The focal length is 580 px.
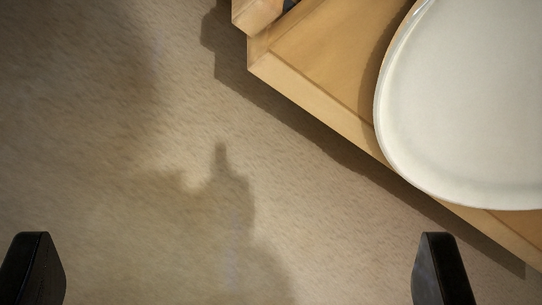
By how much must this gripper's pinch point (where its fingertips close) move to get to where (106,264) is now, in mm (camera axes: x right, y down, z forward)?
(-86, 48, 183)

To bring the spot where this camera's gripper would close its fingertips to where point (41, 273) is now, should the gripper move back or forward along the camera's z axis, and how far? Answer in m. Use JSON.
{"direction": "back", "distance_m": 0.022}

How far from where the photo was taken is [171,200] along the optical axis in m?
0.396

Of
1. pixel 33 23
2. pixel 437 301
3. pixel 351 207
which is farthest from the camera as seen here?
pixel 351 207

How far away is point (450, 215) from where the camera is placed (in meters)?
0.745

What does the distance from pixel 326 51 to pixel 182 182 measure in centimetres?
14.1

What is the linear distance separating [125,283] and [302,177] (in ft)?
0.762

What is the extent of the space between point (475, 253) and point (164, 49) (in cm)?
48.9

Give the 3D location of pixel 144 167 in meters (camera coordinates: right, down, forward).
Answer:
(-0.086, 0.010, 0.392)

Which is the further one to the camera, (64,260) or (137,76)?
(137,76)

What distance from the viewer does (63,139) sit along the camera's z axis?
355 millimetres

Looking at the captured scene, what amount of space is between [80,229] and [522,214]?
364mm

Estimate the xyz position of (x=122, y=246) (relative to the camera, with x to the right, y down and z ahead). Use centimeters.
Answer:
(-8.9, 5.6, 34.7)

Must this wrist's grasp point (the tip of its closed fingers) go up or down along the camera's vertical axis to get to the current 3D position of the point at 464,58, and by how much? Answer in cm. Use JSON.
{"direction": "up", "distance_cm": 7.2}

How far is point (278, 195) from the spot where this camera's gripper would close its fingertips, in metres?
0.341

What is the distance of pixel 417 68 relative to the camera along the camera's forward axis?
0.352 m

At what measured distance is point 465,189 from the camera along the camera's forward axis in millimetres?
443

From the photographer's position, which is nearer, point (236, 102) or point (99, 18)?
point (99, 18)

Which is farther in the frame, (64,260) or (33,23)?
(33,23)

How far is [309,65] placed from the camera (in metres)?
0.359

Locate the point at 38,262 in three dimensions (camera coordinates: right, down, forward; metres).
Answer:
(-0.051, 0.024, 0.127)

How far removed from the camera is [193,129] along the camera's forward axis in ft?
1.477

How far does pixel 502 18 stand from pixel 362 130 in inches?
4.64

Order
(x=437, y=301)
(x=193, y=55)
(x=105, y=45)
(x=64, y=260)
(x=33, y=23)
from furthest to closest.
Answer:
(x=193, y=55) > (x=105, y=45) > (x=33, y=23) > (x=64, y=260) > (x=437, y=301)

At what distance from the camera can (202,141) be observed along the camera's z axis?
451 millimetres

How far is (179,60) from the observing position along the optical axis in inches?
19.00

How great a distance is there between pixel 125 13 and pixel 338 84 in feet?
0.639
